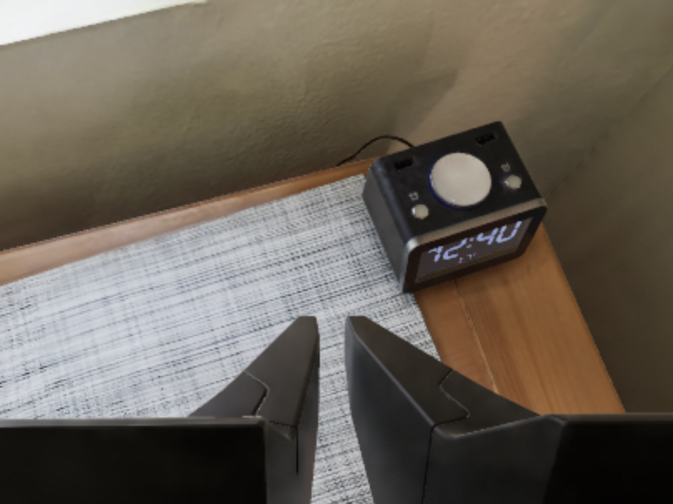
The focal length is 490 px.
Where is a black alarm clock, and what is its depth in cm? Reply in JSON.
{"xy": [438, 198], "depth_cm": 32.3}
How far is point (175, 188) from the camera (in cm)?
52.2
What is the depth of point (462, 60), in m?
0.438
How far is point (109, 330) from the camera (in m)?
0.374
